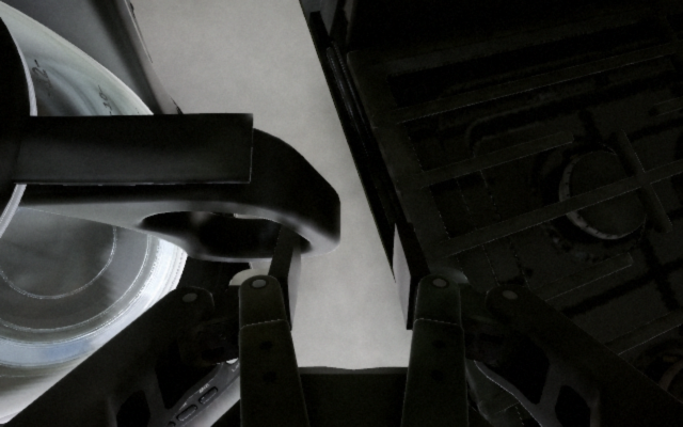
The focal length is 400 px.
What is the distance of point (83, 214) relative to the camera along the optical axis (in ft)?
0.338

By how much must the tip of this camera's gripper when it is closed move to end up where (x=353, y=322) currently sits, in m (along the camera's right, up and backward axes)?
(0.006, -0.063, -0.114)

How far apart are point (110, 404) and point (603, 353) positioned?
108 mm

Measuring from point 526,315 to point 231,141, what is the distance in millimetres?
85

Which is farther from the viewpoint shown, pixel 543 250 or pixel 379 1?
pixel 543 250

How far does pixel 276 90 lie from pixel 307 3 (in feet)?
0.700

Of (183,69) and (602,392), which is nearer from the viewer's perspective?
(602,392)

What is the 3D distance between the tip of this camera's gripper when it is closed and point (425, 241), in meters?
0.118

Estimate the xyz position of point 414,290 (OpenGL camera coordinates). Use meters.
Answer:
(0.023, -0.024, -0.125)

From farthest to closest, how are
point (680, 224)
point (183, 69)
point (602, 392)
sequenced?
point (680, 224), point (183, 69), point (602, 392)

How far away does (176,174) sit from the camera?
0.086 meters

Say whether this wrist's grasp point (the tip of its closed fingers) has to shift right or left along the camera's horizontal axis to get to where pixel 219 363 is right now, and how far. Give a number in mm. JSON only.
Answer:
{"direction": "left", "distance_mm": 39}

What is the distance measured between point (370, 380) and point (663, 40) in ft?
1.447

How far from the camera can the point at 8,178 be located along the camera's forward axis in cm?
8.6

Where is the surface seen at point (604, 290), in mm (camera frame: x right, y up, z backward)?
(232, -68, -350)

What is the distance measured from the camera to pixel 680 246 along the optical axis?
14.81 inches

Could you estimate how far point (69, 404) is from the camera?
0.079 m

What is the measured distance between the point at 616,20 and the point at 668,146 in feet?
0.474

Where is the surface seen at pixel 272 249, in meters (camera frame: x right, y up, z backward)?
(-0.033, -0.017, -0.189)

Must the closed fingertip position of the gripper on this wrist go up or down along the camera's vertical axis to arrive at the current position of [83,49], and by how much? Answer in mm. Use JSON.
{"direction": "up", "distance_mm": 81}

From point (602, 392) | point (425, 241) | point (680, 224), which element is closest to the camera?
point (602, 392)

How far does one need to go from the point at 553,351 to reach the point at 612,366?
0.012m

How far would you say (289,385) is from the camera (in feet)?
0.255

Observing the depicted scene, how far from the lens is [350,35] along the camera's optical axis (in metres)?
0.298

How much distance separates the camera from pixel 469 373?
0.834 ft

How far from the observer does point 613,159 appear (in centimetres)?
35.0
